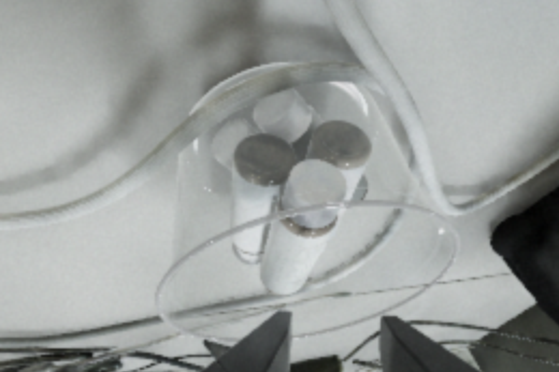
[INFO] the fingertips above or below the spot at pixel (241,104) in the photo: Below
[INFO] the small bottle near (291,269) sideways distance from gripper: Left by 16 millimetres
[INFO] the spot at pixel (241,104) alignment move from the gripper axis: Left by 31 millimetres and up by 64 millimetres
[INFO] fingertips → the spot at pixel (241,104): 77 millimetres
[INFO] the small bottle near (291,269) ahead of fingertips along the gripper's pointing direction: 51 millimetres
